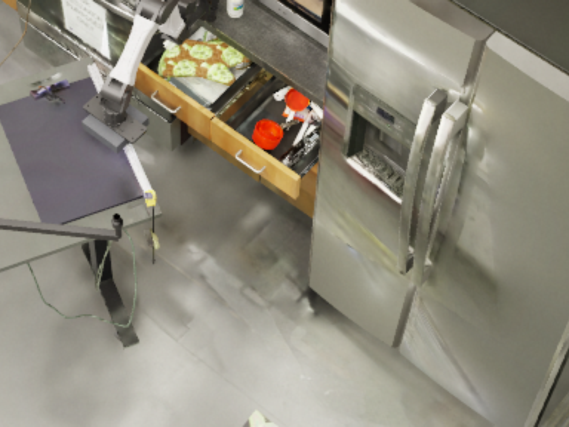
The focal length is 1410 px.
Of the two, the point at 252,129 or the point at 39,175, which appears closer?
the point at 39,175

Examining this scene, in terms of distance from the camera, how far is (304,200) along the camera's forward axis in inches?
194.17

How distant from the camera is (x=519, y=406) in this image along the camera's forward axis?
440.5cm

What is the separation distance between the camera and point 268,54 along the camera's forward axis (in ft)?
14.483

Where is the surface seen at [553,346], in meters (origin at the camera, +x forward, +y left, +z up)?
(4.021, -0.767, -0.378)

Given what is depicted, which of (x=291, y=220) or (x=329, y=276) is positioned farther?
(x=291, y=220)

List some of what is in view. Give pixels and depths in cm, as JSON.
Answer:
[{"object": "fridge door", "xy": [494, 269], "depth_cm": 394.0}, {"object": "red measuring cup", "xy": [263, 144], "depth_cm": 434.8}, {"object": "open drawer", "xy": [228, 134], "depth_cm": 431.8}]

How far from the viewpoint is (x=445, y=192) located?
386.4cm

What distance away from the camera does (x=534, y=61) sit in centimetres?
328.8

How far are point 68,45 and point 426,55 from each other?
2012 millimetres

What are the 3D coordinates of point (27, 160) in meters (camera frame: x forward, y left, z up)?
(4.148, 0.760, 0.156)

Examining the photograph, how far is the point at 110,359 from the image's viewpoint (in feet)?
15.671

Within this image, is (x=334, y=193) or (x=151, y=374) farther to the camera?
(x=151, y=374)

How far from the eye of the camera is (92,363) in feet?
15.634

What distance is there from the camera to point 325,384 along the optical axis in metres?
4.762

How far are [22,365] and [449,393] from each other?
1.448m

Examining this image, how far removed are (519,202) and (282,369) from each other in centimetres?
141.7

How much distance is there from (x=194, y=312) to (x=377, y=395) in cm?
69.3
